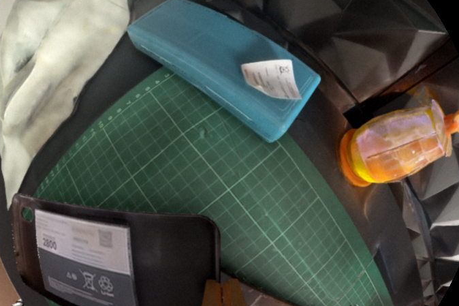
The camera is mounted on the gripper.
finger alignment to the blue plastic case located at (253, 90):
Right: 0.021 m / up: 0.103 m.
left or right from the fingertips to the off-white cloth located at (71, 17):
Left.
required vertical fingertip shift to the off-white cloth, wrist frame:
Up: 0.198 m.
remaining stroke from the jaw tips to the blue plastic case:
0.042 m.
